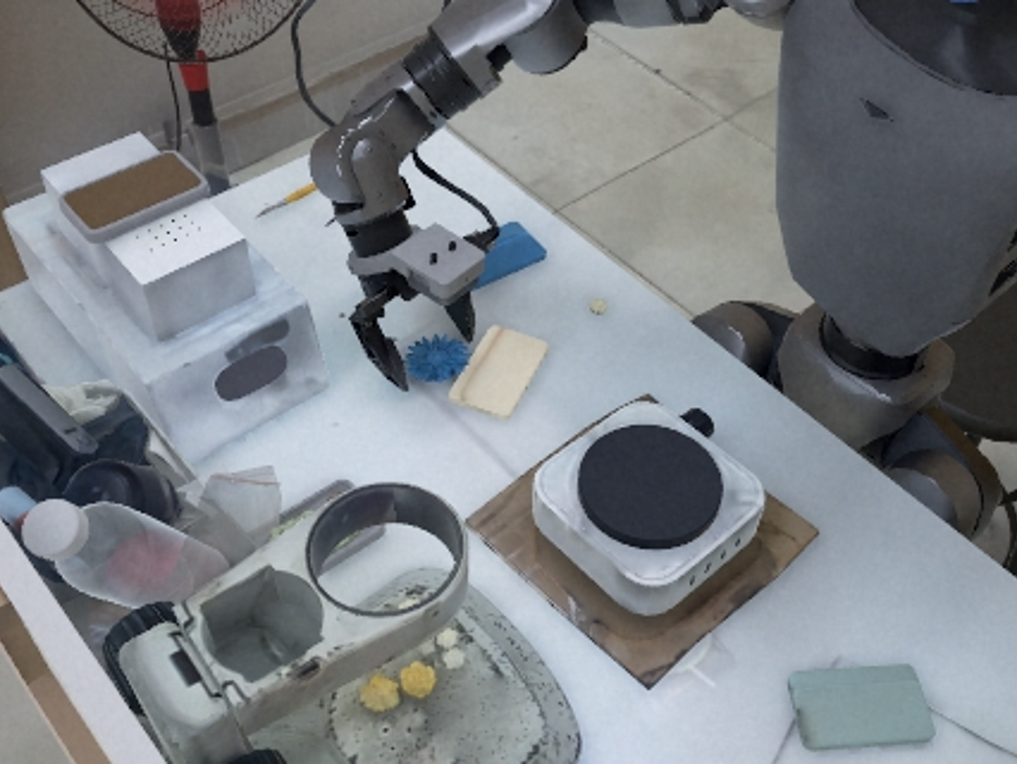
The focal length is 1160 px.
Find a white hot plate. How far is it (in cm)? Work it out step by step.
Location: (660, 512)
Edge pixels: (589, 431), (709, 575)
Span in pixels = √((709 − 589)² + (575 − 431)²) = 187 px
Actual span ≈ 13.9 cm
Distance = focal length × actual span ÷ span in pixels = 1160 × 13.9 ÷ 187 = 86.2 cm
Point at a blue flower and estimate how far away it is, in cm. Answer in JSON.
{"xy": [423, 359], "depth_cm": 96.7}
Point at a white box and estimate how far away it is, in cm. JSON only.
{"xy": [192, 242], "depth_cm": 85.5}
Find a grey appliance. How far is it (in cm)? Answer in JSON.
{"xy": [244, 655], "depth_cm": 59.9}
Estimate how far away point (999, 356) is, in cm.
137.0
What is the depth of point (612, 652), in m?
0.804
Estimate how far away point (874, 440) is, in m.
1.017
